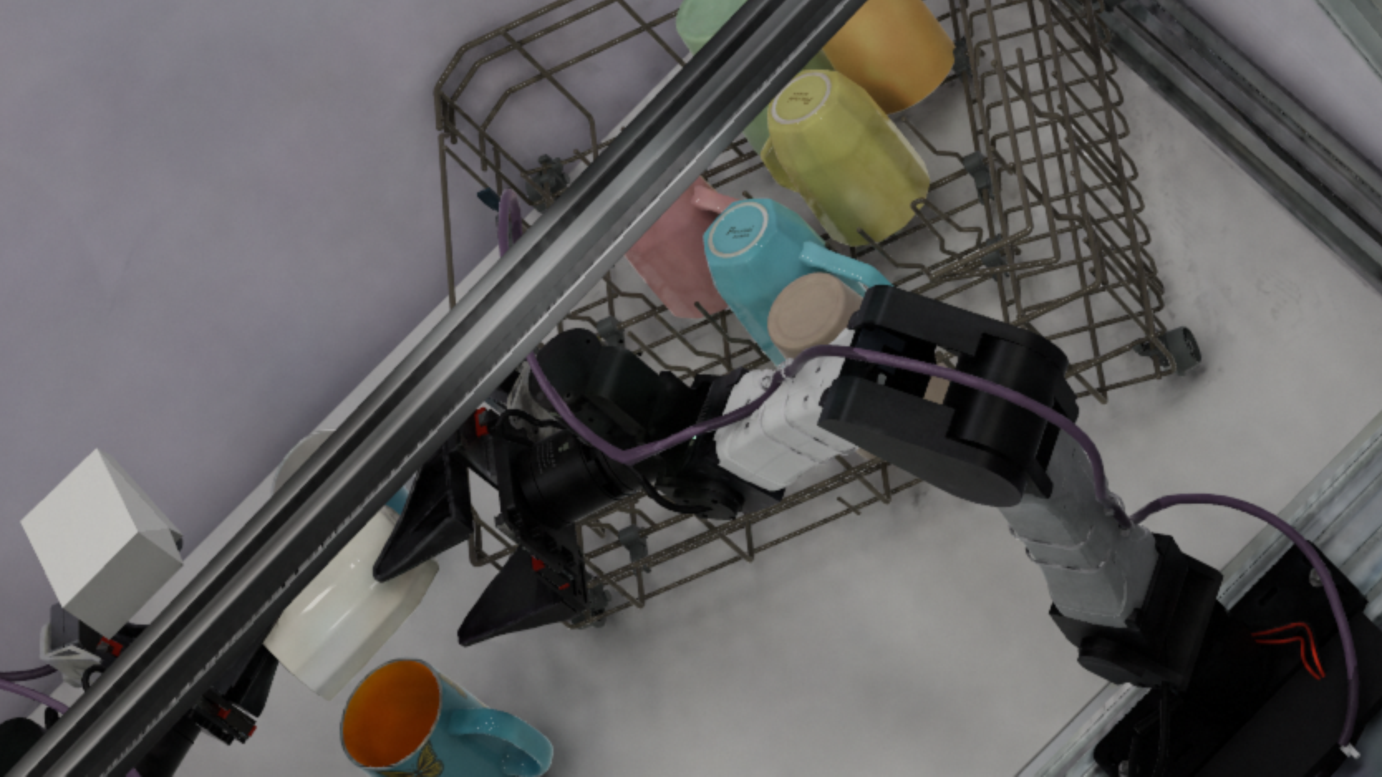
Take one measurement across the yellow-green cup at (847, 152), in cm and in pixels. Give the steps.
Physical size ≈ 8.4 cm
Edges: (802, 198), (886, 114)
Size in the image = sqrt((886 - 802)^2 + (198 - 114)^2) = 119 px
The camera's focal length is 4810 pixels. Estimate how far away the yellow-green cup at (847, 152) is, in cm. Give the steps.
Depth = focal length * physical size / size in the image = 4810 * 8.4 / 119 = 339.5 cm
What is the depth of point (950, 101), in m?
3.490
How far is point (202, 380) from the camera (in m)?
3.588
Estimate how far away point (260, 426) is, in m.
3.642
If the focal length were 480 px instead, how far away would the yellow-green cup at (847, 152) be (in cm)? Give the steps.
Depth = focal length * physical size / size in the image = 480 * 8.4 / 119 = 33.9 cm
